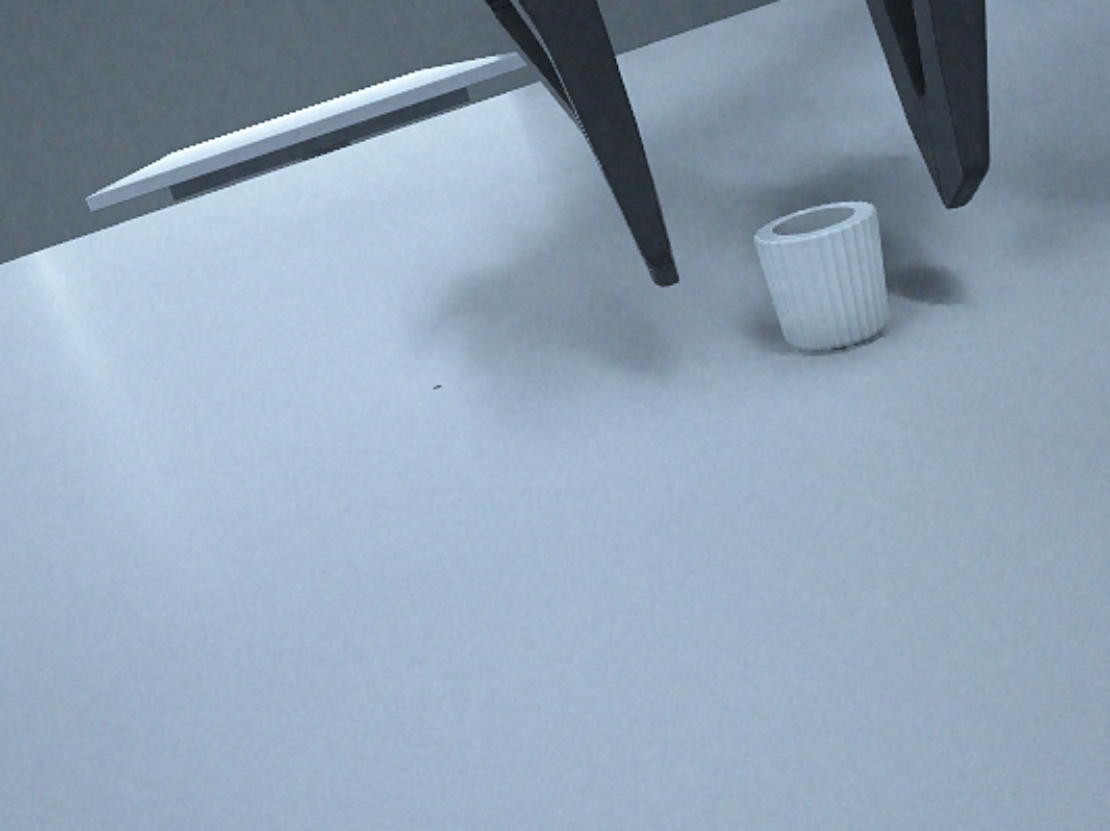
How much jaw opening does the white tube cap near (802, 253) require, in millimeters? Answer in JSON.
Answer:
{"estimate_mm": 15}
